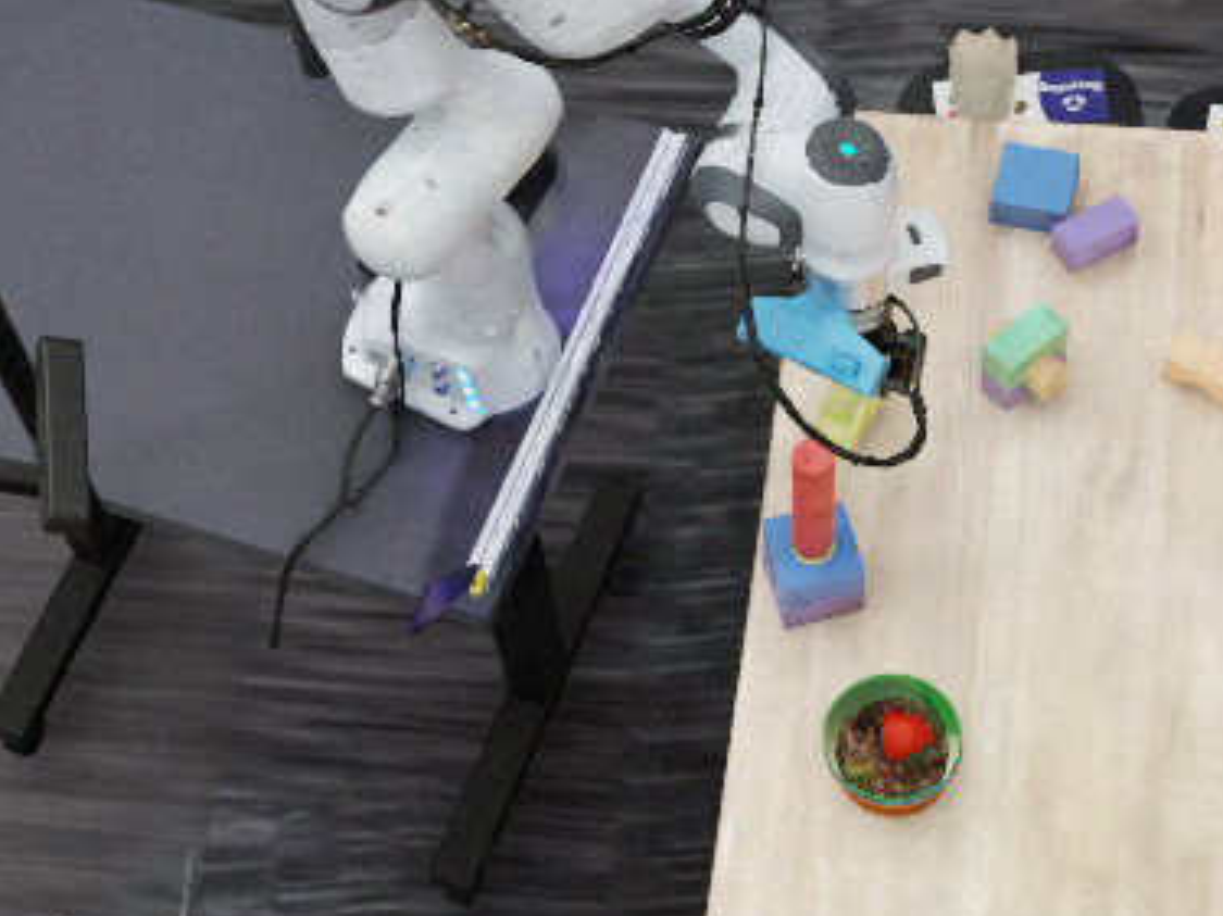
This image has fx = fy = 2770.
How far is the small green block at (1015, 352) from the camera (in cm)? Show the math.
Real size: about 8.4 cm
Edge pixels: (988, 374), (1059, 318)
Size in pixels = sqrt((1059 - 988)^2 + (374 - 318)^2) = 90 px
Distance from the camera = focal length * real size / size in pixels = 2770 * 8.4 / 90 = 258.5 cm
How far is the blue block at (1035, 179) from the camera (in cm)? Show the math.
Real size: about 8.4 cm
Edge pixels: (1026, 227), (1042, 146)
Size in pixels = sqrt((1042 - 1026)^2 + (227 - 146)^2) = 83 px
Distance from the camera = focal length * real size / size in pixels = 2770 * 8.4 / 83 = 280.3 cm
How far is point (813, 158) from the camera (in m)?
2.29
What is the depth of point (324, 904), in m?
3.48
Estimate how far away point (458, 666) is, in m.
3.64
